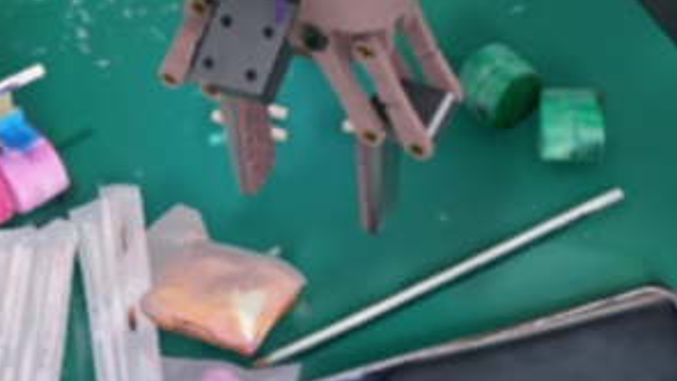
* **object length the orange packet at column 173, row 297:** 0.073 meters
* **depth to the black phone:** 0.690 meters
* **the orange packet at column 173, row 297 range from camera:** 0.734 meters
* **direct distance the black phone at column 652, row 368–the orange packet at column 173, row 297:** 0.198 meters
